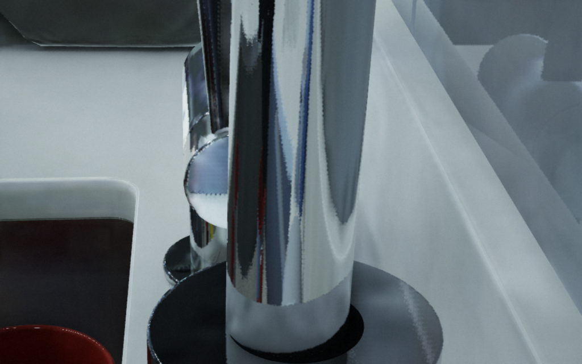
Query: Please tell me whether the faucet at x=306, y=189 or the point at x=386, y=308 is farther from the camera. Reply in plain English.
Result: Comparing the faucet at x=306, y=189 with the point at x=386, y=308, the object at greater depth is the point at x=386, y=308.
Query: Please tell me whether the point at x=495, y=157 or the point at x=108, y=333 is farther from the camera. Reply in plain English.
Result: Comparing the point at x=495, y=157 with the point at x=108, y=333, the object at greater depth is the point at x=108, y=333.
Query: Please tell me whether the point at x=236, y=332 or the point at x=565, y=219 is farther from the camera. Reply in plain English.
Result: Comparing the point at x=236, y=332 with the point at x=565, y=219, the object at greater depth is the point at x=565, y=219.
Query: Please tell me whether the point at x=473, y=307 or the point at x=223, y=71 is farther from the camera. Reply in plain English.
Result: Comparing the point at x=473, y=307 with the point at x=223, y=71, the object at greater depth is the point at x=223, y=71.
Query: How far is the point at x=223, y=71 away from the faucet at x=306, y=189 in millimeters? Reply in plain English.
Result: The point at x=223, y=71 and the faucet at x=306, y=189 are 166 mm apart.
